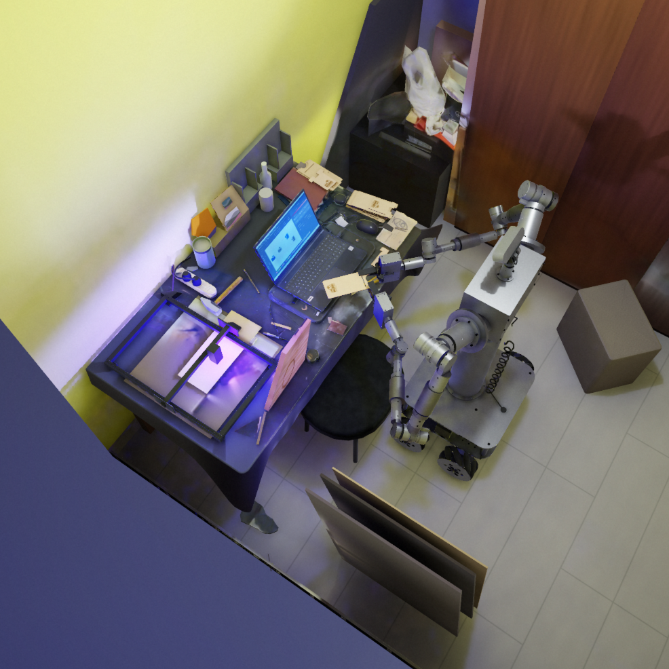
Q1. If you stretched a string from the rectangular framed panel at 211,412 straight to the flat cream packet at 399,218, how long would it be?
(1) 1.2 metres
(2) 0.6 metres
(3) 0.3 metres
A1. 1

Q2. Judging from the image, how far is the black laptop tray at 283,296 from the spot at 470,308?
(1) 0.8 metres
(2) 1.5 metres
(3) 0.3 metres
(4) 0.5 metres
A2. 1

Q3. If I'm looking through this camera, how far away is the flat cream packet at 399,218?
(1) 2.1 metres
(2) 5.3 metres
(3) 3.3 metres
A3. 3

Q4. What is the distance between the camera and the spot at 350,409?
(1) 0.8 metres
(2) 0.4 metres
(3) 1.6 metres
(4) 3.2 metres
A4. 4

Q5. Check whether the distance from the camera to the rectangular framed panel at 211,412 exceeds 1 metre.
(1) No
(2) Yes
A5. 2

